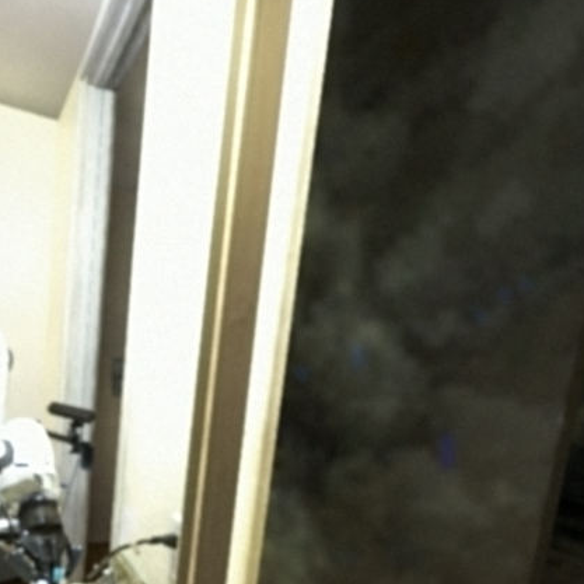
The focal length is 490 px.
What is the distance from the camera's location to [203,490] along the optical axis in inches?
20.55

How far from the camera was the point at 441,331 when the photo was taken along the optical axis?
0.718 meters

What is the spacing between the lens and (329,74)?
3.271 feet

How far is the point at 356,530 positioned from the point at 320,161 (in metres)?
0.622

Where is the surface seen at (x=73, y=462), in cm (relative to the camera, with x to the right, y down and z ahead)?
(-92.8, 74.1, 183.1)

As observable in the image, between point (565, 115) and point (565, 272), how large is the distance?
6.78 inches

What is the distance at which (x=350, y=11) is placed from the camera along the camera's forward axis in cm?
99.2

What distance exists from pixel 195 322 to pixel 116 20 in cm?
135.3

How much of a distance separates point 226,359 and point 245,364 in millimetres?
27

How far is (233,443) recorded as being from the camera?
551 mm

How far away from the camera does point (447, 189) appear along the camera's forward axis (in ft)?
2.533

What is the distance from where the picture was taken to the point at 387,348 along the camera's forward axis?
0.771 m

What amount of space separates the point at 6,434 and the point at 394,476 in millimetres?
668

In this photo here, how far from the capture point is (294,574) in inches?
30.59

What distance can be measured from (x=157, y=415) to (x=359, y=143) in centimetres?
57.1

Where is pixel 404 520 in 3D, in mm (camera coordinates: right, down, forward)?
(159, 336, 672)

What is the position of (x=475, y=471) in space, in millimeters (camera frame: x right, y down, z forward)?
(226, 241, 629)

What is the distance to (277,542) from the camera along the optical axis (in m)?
0.823
